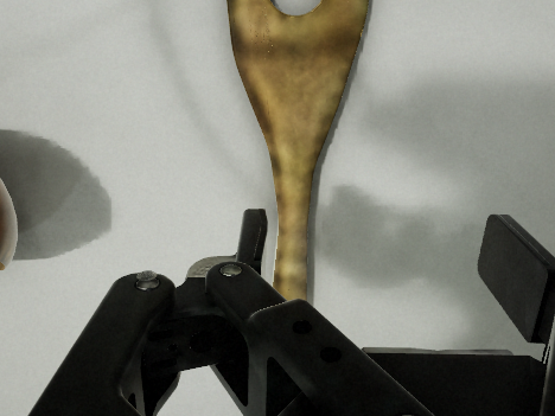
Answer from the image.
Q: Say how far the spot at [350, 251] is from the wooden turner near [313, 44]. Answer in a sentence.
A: Between the spot at [350, 251] and the wooden turner near [313, 44], the distance is 10.7 cm.
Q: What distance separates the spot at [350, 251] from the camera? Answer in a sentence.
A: The spot at [350, 251] is at a depth of 26.6 cm.
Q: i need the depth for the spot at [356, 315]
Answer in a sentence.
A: From the lens, the spot at [356, 315] is about 28.3 cm away.
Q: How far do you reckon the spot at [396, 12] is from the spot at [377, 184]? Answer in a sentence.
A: The estimated distance from the spot at [377, 184] to the spot at [396, 12] is 7.9 cm.
